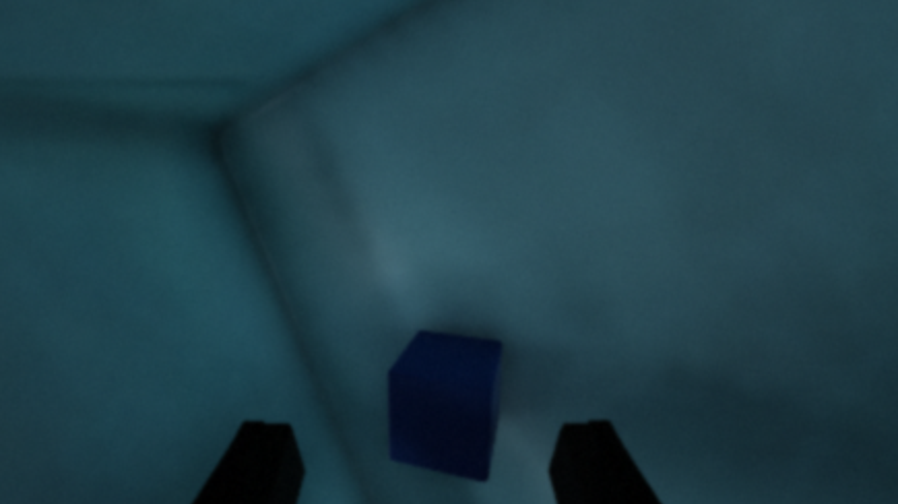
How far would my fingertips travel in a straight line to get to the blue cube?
1.6 cm
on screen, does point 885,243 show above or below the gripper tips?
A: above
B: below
A
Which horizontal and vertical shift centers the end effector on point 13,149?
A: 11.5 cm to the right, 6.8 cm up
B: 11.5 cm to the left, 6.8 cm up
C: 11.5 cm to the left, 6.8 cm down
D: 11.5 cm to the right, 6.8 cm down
B
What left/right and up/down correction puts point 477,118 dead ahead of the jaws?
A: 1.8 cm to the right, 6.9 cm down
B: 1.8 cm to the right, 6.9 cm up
B
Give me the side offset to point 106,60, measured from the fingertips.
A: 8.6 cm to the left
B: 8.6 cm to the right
A
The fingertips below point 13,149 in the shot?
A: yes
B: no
A
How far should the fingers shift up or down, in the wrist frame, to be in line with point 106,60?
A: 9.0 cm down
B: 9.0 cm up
B
